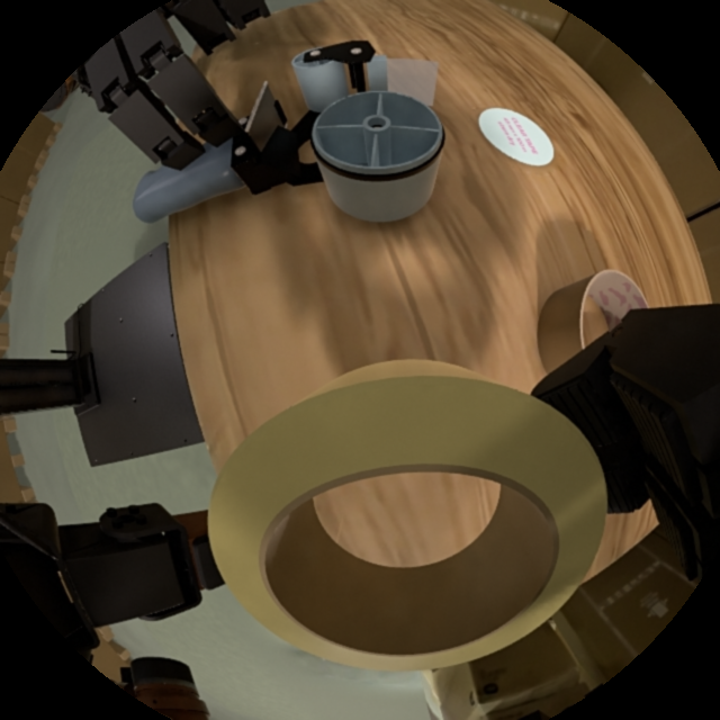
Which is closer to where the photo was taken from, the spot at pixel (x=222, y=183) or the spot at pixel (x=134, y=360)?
The spot at pixel (x=222, y=183).
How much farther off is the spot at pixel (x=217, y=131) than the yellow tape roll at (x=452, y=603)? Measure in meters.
0.047 metres.
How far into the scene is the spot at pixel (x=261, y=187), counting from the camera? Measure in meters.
0.171 metres.
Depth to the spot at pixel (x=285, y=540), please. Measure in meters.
0.073 metres.
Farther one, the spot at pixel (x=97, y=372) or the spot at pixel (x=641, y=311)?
The spot at pixel (x=97, y=372).
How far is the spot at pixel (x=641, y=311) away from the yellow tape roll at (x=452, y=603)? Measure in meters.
0.112 metres.
